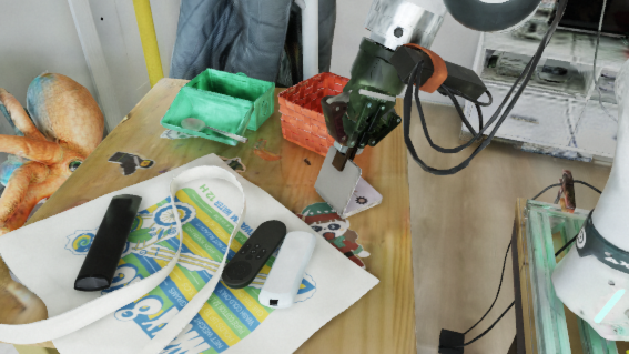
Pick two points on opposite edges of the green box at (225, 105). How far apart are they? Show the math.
True span ≈ 15.9 cm
Edge pixels: (177, 93), (269, 117)
Span in the image = √((269 - 177)² + (117 - 93)²) = 95 px
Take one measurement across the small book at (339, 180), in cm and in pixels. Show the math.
True span ≈ 8.9 cm
Edge pixels: (323, 163), (365, 209)
Span in the image = √((365 - 323)² + (209 - 163)²) = 62 px
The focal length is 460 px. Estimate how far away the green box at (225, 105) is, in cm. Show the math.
Depth = focal length × true span / span in the image = 460 × 15.9 / 95 = 77.0 cm
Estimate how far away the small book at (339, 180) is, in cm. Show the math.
Depth = focal length × true span / span in the image = 460 × 8.9 / 62 = 66.0 cm
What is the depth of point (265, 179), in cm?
69.4
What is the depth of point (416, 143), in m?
2.565
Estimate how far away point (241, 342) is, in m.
0.470
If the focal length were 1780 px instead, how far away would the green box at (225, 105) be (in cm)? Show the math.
Depth = focal length × true span / span in the image = 1780 × 15.9 / 95 = 297.9 cm
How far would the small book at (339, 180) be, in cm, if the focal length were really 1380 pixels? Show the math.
Depth = focal length × true span / span in the image = 1380 × 8.9 / 62 = 198.1 cm
